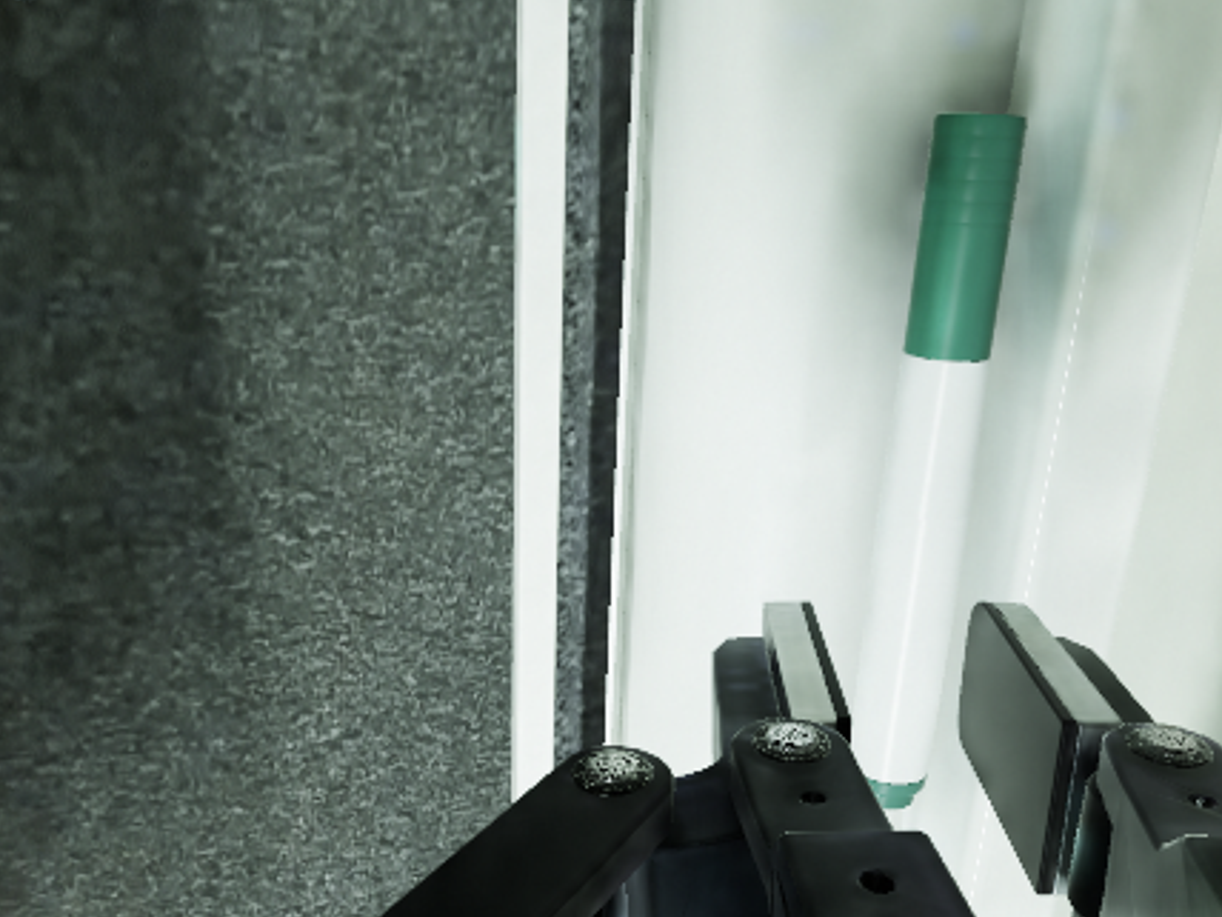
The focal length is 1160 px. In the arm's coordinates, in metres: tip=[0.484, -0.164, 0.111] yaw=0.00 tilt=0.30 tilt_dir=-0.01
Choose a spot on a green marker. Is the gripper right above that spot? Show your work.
Green marker: pixel (943, 472)
Where the gripper would land: (705, 513)
Gap right in the picture ≈ 0.041 m
Gap up in the picture ≈ 0.009 m
Picture right, in the arm's axes = (cos(yaw), sin(yaw)) = (cos(0.00), sin(0.00)) = (1.000, 0.000)
Picture up, in the arm's axes = (-sin(yaw), cos(yaw)) = (0.000, 1.000)
Move = gap right * picture right + gap up * picture up = 0.041 * (1.000, 0.000) + 0.009 * (0.000, 1.000) = (0.041, 0.009) m
New position = tip + move = (0.484, -0.164) + (0.041, 0.009) = (0.525, -0.155) m
Distance to move = sqrt(0.041^2 + 0.009^2) = 0.042 m
Lined up (within 0.02 m)? 0.042 >= 0.02, so no
